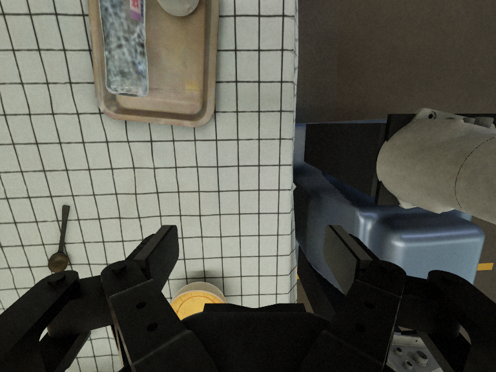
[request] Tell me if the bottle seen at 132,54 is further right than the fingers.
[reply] no
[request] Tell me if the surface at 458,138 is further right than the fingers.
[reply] yes
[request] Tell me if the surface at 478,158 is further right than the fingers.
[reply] yes
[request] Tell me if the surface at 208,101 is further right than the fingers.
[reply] no
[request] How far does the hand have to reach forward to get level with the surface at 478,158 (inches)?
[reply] 5.6
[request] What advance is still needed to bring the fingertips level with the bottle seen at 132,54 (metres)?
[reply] 0.219
